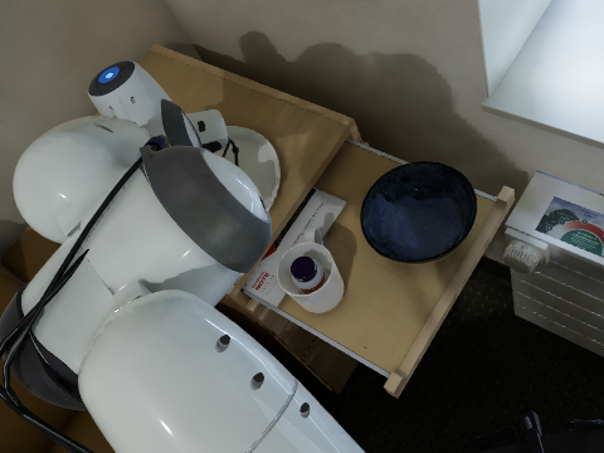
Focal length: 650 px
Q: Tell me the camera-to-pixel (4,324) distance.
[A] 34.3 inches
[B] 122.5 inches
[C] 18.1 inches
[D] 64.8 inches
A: C
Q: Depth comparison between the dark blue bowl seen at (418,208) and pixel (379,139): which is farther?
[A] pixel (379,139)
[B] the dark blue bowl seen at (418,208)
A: A
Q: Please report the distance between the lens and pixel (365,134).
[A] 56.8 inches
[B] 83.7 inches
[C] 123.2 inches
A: A
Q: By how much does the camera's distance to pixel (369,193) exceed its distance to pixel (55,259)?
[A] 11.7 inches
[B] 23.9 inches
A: B
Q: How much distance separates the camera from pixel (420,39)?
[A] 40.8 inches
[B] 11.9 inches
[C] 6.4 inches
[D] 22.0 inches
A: A
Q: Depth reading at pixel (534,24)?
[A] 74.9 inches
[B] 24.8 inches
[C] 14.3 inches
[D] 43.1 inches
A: D
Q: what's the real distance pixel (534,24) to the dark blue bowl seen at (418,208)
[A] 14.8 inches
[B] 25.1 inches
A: A
